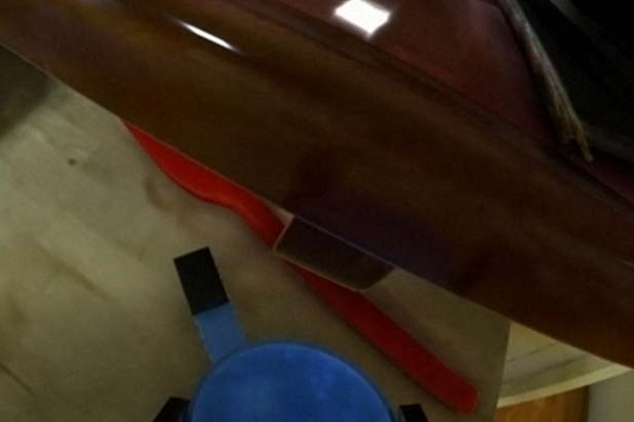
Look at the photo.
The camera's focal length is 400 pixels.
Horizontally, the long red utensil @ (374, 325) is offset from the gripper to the right.
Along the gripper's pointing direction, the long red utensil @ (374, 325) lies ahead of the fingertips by 2.6 inches.
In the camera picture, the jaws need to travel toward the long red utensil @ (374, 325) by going up.
